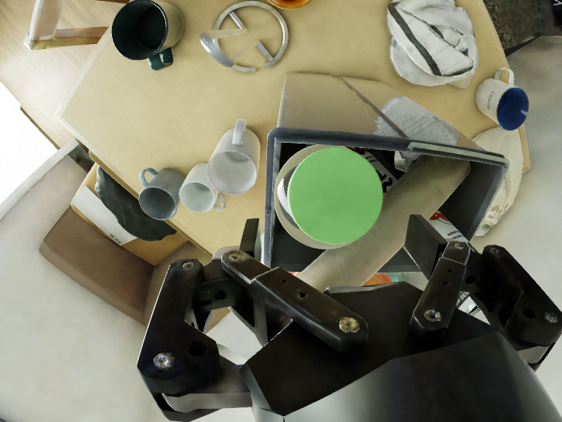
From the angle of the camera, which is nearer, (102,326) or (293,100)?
(293,100)

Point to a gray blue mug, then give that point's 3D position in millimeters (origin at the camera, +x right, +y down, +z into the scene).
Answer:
[162, 186], at (-238, -49, 546)

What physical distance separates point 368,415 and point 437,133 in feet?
0.908

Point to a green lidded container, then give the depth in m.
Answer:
[344,209], 0.170 m

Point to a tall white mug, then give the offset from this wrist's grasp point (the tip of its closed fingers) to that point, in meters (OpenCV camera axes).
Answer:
(241, 149), offset (-0.096, -0.108, 0.294)

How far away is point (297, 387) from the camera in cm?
6.1

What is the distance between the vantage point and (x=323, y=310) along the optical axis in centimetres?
7.7

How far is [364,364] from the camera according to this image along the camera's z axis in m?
0.066

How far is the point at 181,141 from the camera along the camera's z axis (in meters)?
0.573

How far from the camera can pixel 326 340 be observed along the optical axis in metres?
0.072

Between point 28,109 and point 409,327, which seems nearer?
point 409,327

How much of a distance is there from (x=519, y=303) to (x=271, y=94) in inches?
20.51

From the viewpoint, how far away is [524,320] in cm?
6.6

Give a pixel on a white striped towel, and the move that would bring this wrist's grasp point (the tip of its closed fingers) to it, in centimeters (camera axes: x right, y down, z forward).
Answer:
(418,26), offset (20.3, -31.9, 20.9)

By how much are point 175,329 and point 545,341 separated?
4.80 inches

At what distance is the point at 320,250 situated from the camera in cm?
30.6

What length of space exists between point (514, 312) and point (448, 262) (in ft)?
0.107

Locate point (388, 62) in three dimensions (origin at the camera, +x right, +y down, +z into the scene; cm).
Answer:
(20.4, -28.1, 46.9)

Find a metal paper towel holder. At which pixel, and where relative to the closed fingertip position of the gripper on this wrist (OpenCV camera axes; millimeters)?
(227,62), offset (-74, -127, 38)

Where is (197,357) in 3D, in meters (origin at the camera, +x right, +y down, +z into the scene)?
(-0.022, 0.039, 0.067)

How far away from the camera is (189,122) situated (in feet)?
1.800

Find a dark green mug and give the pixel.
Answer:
(150, 21)

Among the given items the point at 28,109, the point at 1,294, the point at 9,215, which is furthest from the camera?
the point at 28,109
